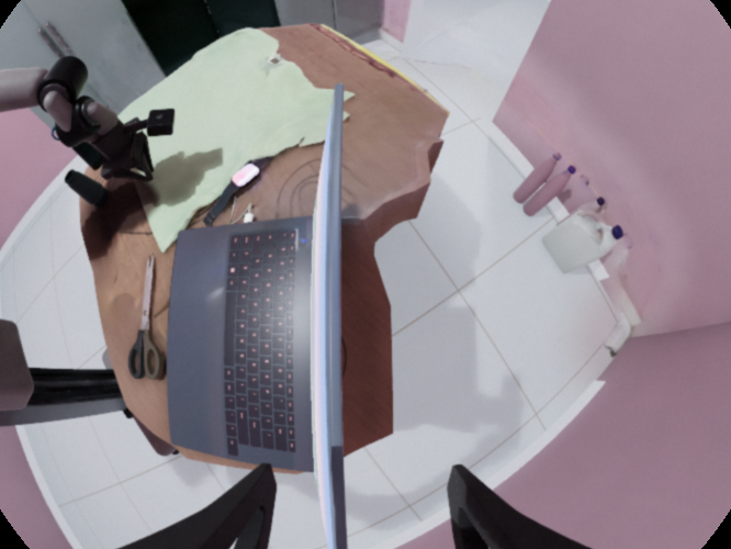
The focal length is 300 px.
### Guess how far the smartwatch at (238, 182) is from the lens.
Approximately 16.5 inches.

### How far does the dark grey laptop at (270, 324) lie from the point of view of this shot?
Approximately 13.9 inches.

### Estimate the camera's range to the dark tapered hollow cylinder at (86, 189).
Approximately 15.4 inches.

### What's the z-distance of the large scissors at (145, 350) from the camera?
Approximately 14.3 inches.

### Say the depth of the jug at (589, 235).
Approximately 33.7 inches.

